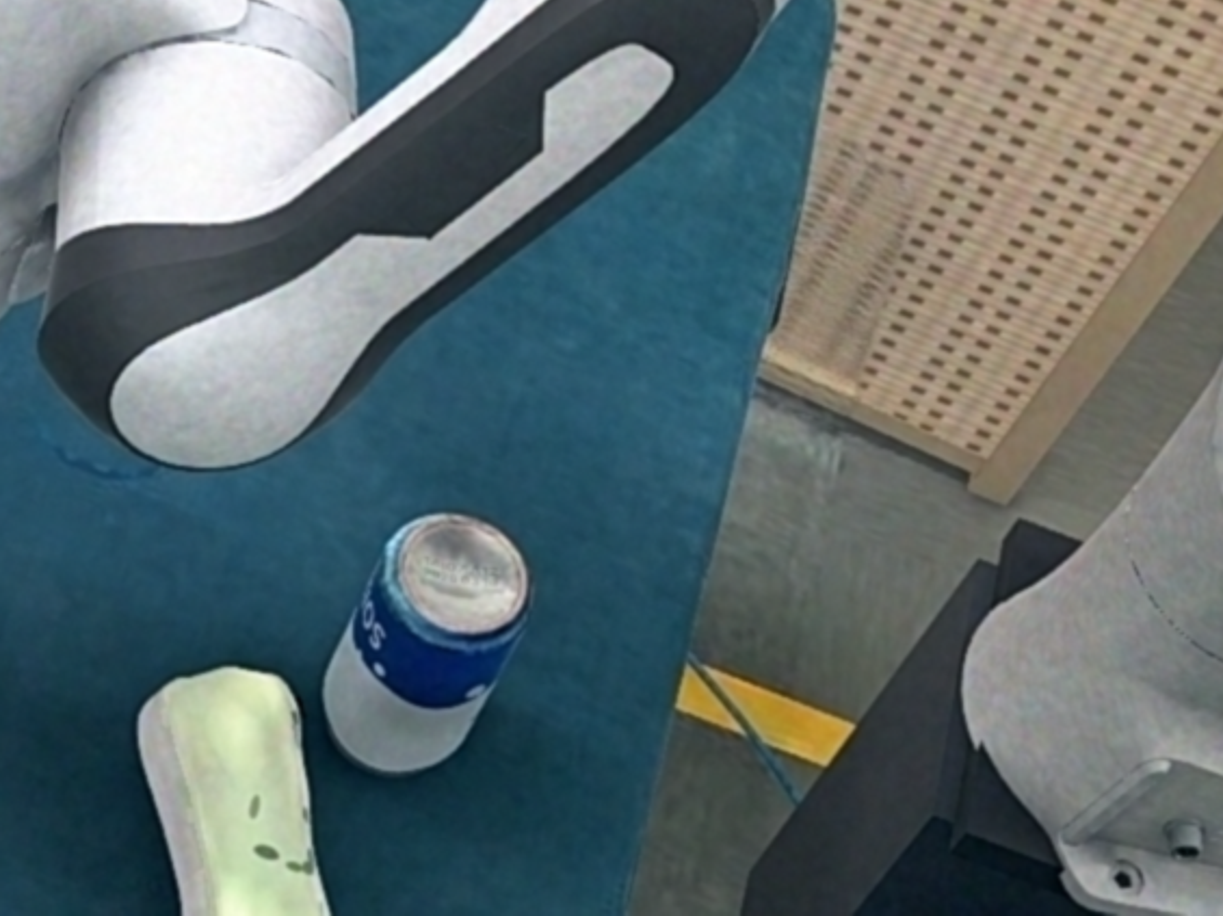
Tell me the distance from the camera to the white bottle at [237, 860].
1.143 meters

Measure the width of the blue white can at [429, 678] from the image.
0.063 meters

What depth does the camera see the blue white can at [429, 678] at?
1.180 meters

